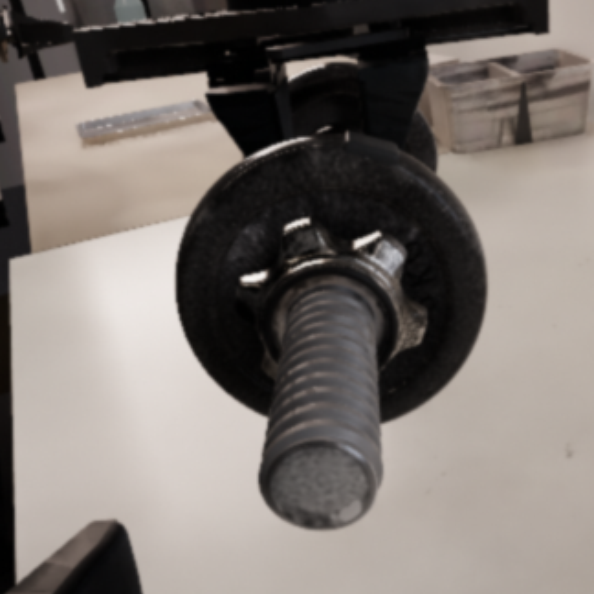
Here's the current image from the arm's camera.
Operator question: is the surface at (406, 87) on the right of the gripper?
[1] Yes
[2] No
Answer: 1
How much more must the gripper move forward for its fingers to be level with the dumbbell bar located at (303, 481)?
[1] 1 inch
[2] 2 inches
Answer: 1
What distance lies between the silver star nut located at (400, 323) and the tips of the gripper?
[1] 4 inches
[2] 3 inches
[3] 6 inches
Answer: 1
The dumbbell bar located at (303, 481), relative to the gripper: left side or right side?
[1] right
[2] left
Answer: 2
Looking down the gripper's axis, how far ahead of the tips is the surface at (231, 17)?
[1] 13 inches
[2] 7 inches
Answer: 2
Seen from my wrist camera, is the surface at (231, 17) above or below my line, and how far?
[1] 3 inches down
[2] 3 inches up
Answer: 2
How far must the end effector move forward until its tips are level with the surface at (406, 87)?
[1] 12 inches
[2] 7 inches
Answer: 2
Does reaching the surface at (231, 17) mean moving the hand left or right?
[1] right
[2] left
Answer: 2
